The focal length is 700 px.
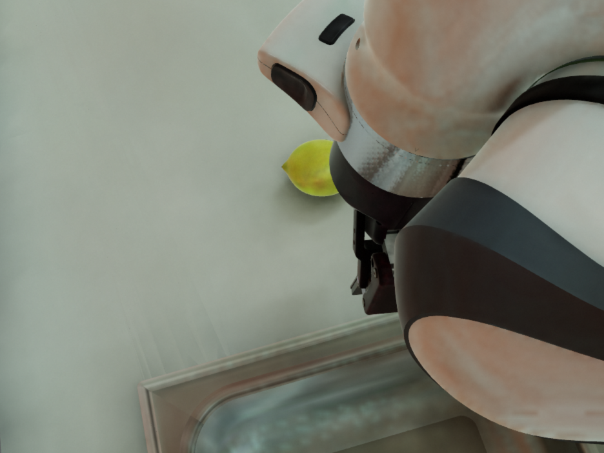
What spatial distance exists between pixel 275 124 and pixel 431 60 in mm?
452

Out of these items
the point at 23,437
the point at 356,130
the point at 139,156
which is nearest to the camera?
the point at 356,130

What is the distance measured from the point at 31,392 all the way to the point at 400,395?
33.6 centimetres

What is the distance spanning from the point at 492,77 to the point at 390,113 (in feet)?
0.19

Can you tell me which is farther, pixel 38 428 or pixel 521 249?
pixel 38 428

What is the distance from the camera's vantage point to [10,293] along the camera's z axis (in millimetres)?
650

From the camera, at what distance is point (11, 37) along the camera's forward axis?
790 millimetres

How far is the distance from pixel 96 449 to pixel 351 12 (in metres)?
0.42

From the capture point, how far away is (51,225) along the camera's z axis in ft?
2.22

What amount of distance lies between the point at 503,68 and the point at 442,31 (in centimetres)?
2.6

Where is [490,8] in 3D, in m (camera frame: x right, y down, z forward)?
(0.062, -0.071, 0.228)

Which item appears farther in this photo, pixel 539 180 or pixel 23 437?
pixel 23 437

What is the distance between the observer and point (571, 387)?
0.20 metres

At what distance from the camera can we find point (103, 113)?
0.73 meters

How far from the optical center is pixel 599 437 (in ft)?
0.70

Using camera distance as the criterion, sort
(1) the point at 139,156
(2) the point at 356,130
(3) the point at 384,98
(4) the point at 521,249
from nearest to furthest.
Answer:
1. (4) the point at 521,249
2. (3) the point at 384,98
3. (2) the point at 356,130
4. (1) the point at 139,156

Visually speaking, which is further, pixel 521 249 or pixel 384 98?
pixel 384 98

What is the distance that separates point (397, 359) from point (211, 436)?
0.18m

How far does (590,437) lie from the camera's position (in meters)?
0.22

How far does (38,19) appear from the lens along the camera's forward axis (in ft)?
2.62

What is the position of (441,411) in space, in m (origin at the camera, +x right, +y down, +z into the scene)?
(0.134, 0.178, 0.675)

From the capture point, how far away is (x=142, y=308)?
631 millimetres

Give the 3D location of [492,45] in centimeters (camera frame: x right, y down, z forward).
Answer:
(6.6, -6.2, 24.1)
